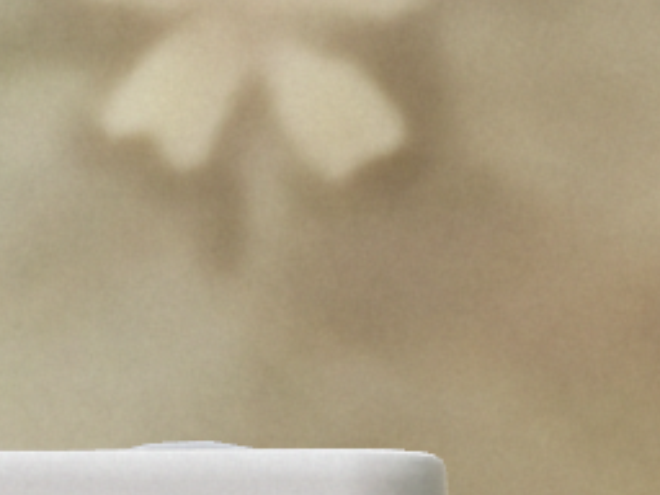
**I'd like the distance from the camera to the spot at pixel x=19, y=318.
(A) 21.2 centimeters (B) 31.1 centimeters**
(B)

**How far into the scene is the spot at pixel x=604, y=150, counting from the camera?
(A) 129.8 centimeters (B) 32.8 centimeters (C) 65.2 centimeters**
(B)

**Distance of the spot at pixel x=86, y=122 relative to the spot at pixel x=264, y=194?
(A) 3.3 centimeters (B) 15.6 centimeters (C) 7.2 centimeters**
(A)

